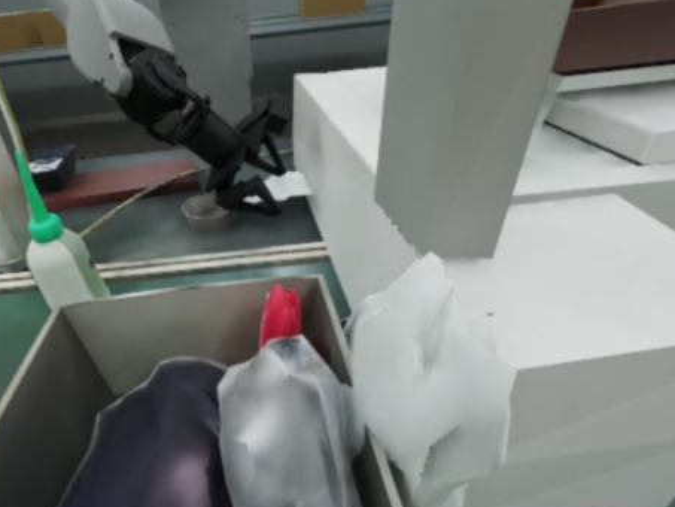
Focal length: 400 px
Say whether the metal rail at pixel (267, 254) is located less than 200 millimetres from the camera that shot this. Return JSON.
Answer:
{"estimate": false}
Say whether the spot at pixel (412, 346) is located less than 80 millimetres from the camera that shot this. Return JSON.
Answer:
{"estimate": false}
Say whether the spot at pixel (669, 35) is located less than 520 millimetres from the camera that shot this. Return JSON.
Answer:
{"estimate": true}
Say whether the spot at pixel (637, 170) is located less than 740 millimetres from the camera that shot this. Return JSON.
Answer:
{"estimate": true}
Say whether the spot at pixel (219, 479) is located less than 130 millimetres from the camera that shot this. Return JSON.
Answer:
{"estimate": false}
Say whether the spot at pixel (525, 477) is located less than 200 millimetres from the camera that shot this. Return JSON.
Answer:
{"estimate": false}
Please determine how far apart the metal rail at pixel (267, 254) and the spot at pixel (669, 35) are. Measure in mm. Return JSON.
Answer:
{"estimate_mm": 377}
